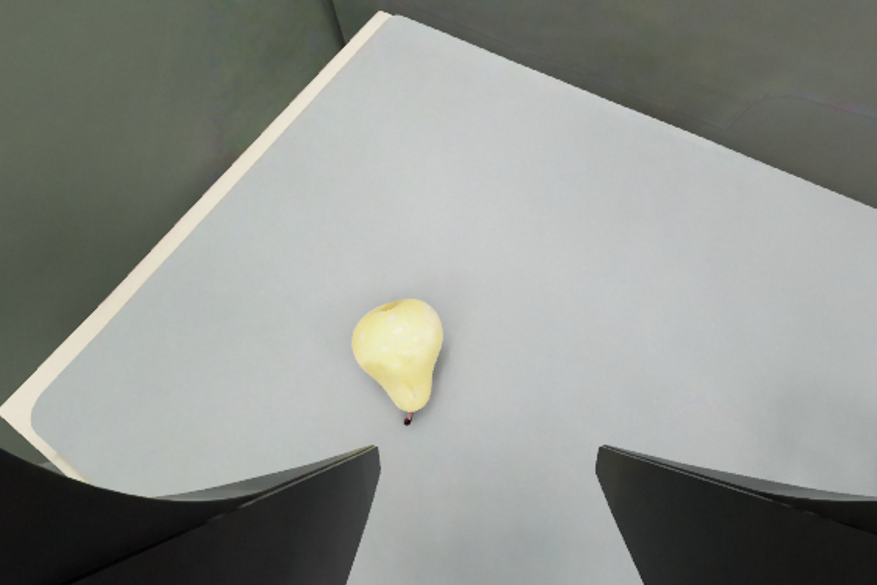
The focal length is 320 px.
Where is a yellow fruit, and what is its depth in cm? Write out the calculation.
Location: (415, 330)
Endpoints: (374, 309), (432, 383)
Size in the image = sqrt((432 - 374)**2 + (383 - 309)**2) = 94 px
True size ~ 7.7 cm
Depth = focal length * true size / size in the image = 320 * 7.7 / 94 = 26.2 cm
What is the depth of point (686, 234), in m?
0.336
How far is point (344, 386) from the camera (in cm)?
28.8
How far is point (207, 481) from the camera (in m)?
0.264
